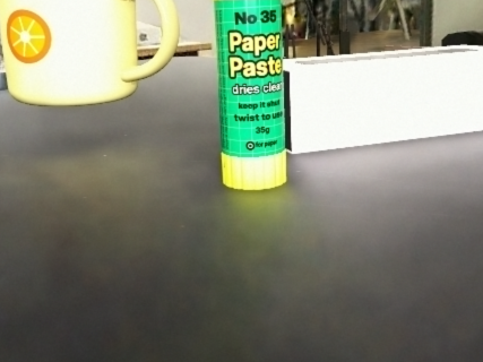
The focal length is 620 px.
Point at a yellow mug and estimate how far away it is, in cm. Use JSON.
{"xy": [71, 11], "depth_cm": 36.7}
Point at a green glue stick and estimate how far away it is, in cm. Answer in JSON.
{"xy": [253, 123], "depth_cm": 27.3}
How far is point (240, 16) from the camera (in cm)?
26.2
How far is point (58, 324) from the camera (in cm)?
17.0
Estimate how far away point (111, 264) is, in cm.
20.8
